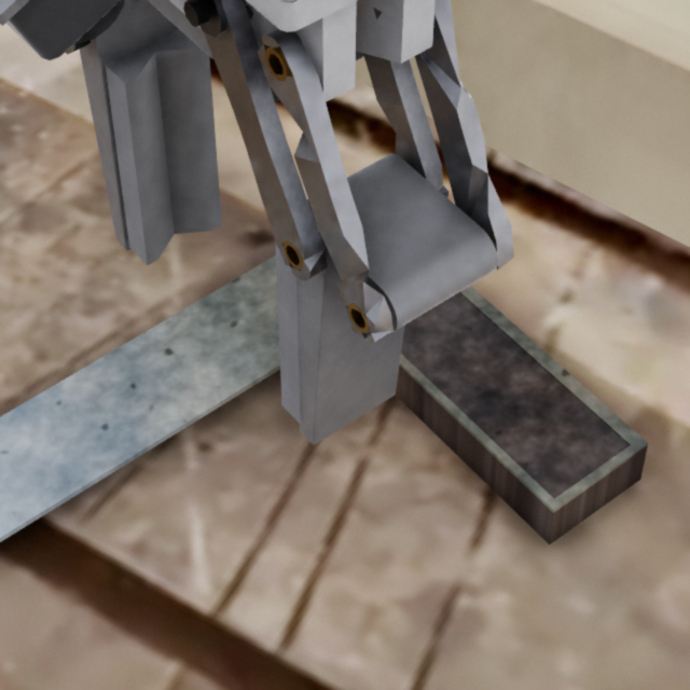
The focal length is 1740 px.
the try square near <557, 418> farther than the point at <374, 210> by ... 5.9 centimetres.
camera range to the point at <601, 69> ... 36.8 centimetres.
closer to camera (the point at <567, 67> vs the point at <72, 36>) ... The point at <72, 36>.
3D dist the point at <114, 119> to the try square near <557, 418> ... 11.5 centimetres.
the point at <525, 376> camera range ... 38.4 centimetres.
